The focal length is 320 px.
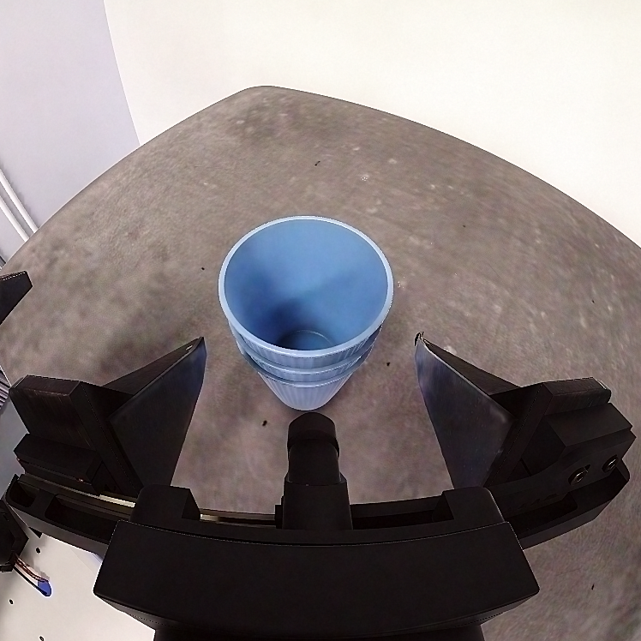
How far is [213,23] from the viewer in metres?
0.527

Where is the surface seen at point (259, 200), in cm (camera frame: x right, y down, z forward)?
(-7.9, -15.4, 39.2)

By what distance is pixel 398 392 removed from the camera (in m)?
0.273

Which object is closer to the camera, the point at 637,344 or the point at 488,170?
the point at 637,344

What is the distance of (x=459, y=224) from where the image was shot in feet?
1.281

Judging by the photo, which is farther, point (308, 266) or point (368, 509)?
point (308, 266)

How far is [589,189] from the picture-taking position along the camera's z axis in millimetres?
442

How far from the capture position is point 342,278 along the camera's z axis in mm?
196

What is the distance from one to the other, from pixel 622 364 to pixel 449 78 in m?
0.554

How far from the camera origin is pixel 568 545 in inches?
7.54

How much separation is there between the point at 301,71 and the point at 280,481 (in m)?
0.764

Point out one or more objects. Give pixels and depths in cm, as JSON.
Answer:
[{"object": "blue cup", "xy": [312, 286], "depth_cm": 21.3}]

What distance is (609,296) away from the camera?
1.151ft

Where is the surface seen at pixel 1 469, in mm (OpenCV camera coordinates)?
(-1302, 610, 749)

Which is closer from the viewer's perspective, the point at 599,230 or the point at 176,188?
the point at 176,188

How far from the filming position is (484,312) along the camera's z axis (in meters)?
0.321

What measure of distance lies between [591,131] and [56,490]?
2.416ft

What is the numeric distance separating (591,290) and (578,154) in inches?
11.16
